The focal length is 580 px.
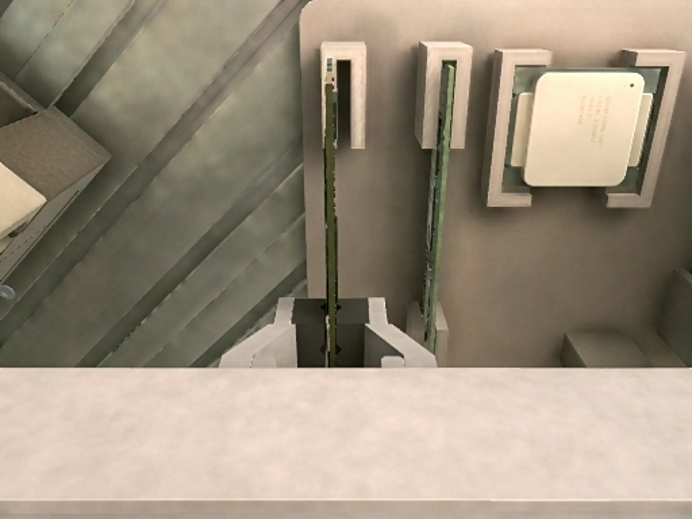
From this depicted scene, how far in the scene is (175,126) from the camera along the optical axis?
0.251m

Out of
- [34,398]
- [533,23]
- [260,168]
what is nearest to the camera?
[34,398]

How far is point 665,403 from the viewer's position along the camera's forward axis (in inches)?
4.70

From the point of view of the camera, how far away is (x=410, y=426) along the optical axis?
11.4 cm

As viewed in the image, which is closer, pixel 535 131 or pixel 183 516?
pixel 183 516

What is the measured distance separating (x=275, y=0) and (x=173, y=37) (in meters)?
0.042

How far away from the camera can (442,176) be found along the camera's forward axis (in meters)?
0.209

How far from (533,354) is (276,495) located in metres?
0.204

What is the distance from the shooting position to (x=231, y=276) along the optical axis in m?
0.268

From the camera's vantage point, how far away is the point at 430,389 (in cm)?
12.3

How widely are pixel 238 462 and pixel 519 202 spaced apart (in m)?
0.164

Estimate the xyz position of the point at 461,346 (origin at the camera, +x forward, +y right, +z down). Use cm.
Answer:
(27.5, 5.5, 4.1)

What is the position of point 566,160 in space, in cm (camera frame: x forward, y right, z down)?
(22.1, 8.4, -3.8)

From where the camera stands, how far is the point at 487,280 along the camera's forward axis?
0.260 meters

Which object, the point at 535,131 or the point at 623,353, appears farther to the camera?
the point at 623,353

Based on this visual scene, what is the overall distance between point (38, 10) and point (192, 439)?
0.624 ft

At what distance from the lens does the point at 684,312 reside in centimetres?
25.0
